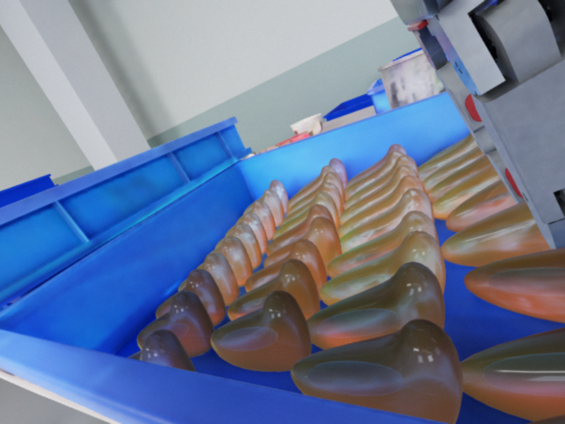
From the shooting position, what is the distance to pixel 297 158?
18.05 inches

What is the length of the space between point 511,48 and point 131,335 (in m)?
0.367

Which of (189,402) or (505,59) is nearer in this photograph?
(189,402)

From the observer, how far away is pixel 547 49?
0.097 metres

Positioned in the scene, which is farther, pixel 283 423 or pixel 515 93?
pixel 515 93

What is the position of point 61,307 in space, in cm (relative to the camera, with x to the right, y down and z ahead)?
(-20.3, 8.7, 25.4)

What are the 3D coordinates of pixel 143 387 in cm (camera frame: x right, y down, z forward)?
(-4.5, 5.7, 9.1)

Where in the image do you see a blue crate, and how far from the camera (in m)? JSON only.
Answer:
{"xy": [85, 214], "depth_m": 0.310}

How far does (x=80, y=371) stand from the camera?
0.111 m

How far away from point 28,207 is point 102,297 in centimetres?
11.0

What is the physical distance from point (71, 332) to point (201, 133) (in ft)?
1.032

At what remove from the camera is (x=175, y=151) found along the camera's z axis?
421mm

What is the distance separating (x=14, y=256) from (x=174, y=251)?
0.498ft

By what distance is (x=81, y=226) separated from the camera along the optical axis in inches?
11.96

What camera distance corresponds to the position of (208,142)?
477mm

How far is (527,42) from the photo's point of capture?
0.097 meters

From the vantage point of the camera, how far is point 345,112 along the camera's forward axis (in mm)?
1925

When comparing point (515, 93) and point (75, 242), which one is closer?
point (515, 93)
